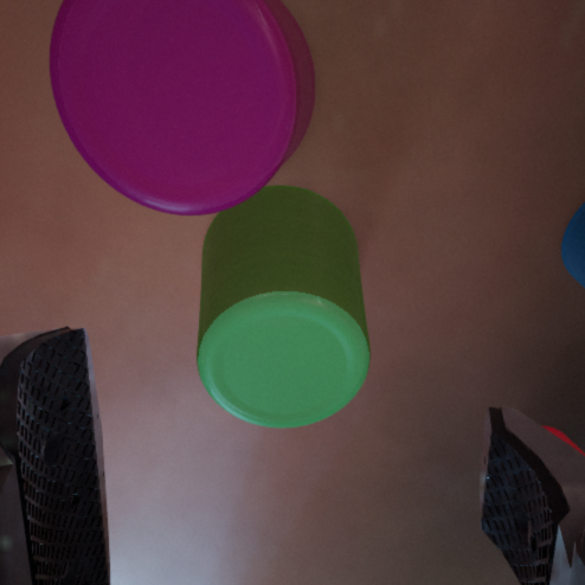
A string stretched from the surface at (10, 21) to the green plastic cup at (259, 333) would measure 6in.
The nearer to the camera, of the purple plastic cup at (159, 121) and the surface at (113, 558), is the purple plastic cup at (159, 121).
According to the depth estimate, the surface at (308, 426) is 10in from the camera.
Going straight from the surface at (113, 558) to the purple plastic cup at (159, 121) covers 14in.
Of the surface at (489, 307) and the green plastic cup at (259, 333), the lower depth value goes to the green plastic cup at (259, 333).
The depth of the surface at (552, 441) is 3in.
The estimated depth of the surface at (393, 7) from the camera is 6in.
